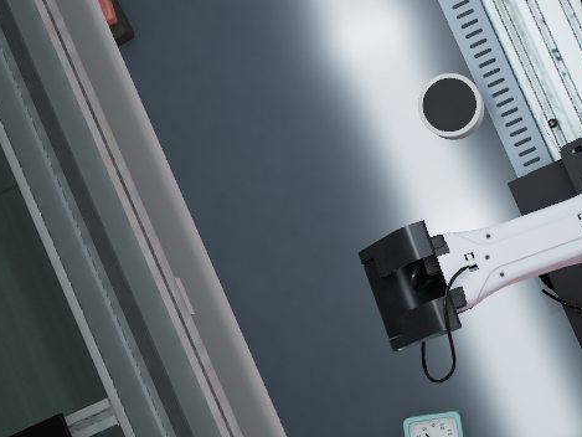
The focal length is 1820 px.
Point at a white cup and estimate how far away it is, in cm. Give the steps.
Position in the image: (456, 97)
Endpoints: (428, 83), (475, 130)
Size in the image = √((475 − 428)² + (130 − 83)²) = 66 px
Physical size ≈ 6.6 cm
Depth = focal length × physical size ÷ size in the image = 1820 × 6.6 ÷ 66 = 182.0 cm
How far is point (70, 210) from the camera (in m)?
0.871
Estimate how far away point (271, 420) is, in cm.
91.5
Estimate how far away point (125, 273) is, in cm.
86.5
